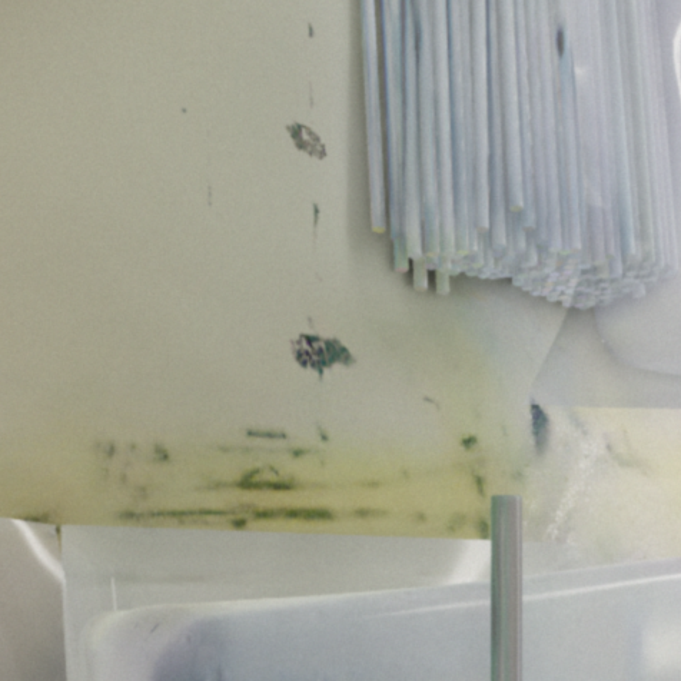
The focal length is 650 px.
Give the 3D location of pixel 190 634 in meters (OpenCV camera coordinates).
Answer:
(-0.032, 0.064, 0.141)

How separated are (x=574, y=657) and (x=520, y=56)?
34.9 cm

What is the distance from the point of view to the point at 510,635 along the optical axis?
0.139 metres

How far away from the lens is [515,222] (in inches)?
15.11

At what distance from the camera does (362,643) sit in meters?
0.154

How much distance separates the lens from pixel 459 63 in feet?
1.322

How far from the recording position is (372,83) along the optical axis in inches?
15.80

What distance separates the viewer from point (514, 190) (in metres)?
0.380

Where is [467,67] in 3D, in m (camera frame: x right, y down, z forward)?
(0.077, -0.152, 0.404)

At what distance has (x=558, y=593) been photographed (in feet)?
0.632

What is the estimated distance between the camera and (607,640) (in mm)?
193

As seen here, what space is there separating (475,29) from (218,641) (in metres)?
0.380

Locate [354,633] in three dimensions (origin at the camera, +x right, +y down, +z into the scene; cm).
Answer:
(0.3, 7.3, 15.4)

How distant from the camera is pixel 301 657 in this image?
0.145 meters
